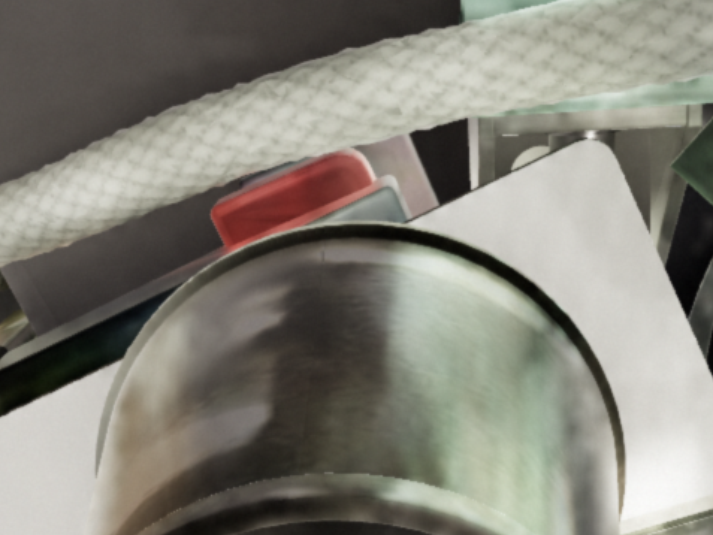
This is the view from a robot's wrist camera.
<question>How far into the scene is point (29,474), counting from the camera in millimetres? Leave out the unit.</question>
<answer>226</answer>
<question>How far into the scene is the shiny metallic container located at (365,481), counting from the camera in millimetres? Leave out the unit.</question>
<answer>95</answer>
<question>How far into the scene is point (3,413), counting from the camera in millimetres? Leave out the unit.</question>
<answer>226</answer>
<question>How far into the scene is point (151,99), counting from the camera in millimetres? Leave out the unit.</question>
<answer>262</answer>
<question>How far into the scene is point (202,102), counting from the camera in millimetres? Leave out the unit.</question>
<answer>219</answer>
